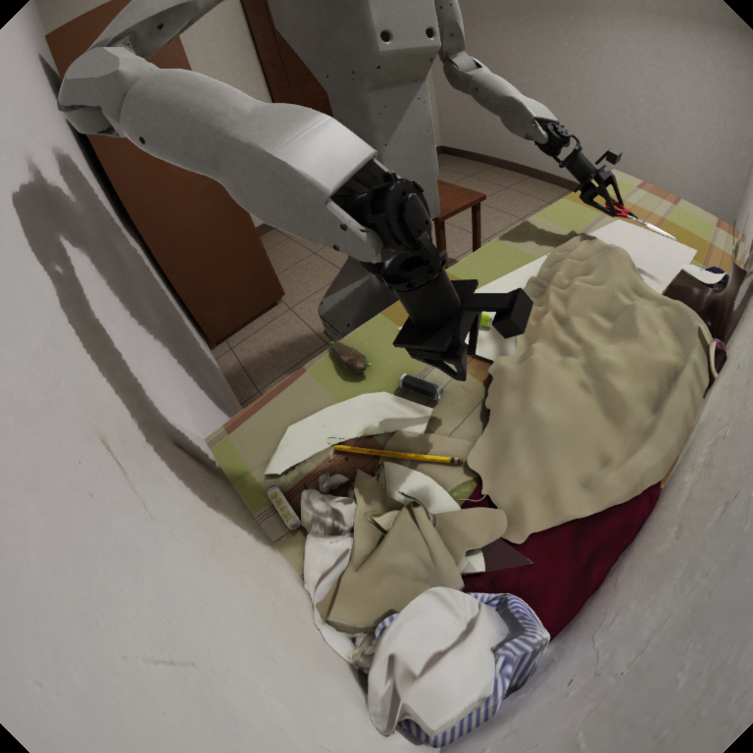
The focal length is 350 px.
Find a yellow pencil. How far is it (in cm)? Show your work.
Position in the image: (444, 459)
Endpoints: (333, 447), (462, 461)
Size in pixels = √((462 − 333)² + (461 − 447)²) = 130 px
Actual size ≈ 17.8 cm
Depth = focal length × actual size ÷ size in pixels = 350 × 17.8 ÷ 130 = 47.9 cm
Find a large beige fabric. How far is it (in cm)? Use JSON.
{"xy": [575, 373], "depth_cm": 44.5}
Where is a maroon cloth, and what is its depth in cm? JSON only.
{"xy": [573, 570], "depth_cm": 31.7}
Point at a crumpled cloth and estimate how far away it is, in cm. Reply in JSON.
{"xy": [429, 677], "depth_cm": 20.2}
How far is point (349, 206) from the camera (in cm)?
29.0
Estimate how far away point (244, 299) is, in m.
1.782
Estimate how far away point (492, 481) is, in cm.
40.8
